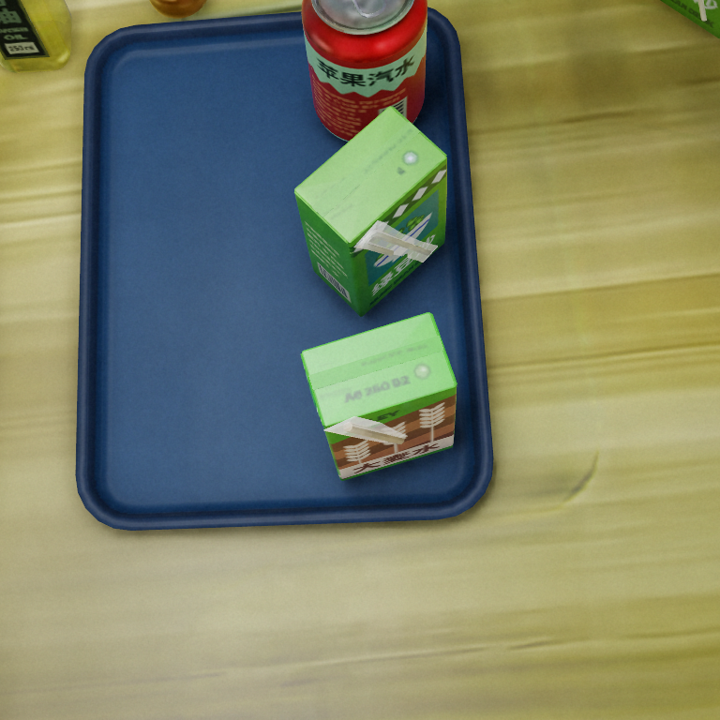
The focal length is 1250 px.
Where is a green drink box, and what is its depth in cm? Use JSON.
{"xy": [412, 404], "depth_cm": 55.1}
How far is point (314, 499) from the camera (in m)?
0.644
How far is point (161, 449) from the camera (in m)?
0.662
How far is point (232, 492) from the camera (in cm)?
65.1
